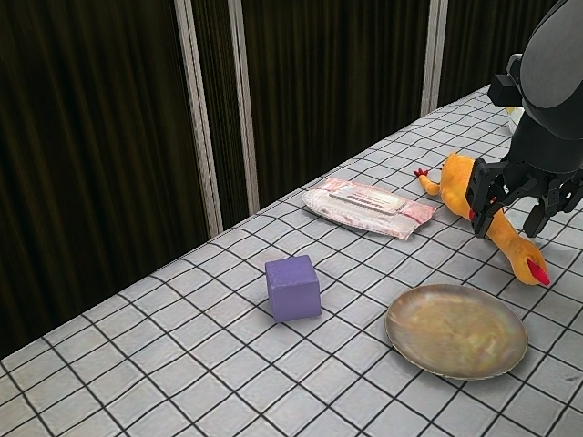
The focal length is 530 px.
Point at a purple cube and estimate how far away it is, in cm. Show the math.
Pixel: (301, 291)
Opposite edges: (288, 258), (299, 319)
Span in pixels = sqrt((299 - 288)**2 + (319 - 258)**2) = 62 px
Real span ~ 6.6 cm
Depth = focal length * real span / span in pixels = 530 * 6.6 / 62 = 56.4 cm
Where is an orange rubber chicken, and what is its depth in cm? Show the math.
Pixel: (522, 262)
Opposite edges: (508, 258), (531, 242)
Span in pixels = sqrt((531 - 508)**2 + (258 - 242)**2) = 28 px
Real span ~ 3.1 cm
Depth = focal length * real span / span in pixels = 530 * 3.1 / 28 = 58.7 cm
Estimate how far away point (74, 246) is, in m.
0.850
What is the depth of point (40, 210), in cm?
79.4
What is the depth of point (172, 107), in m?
0.854
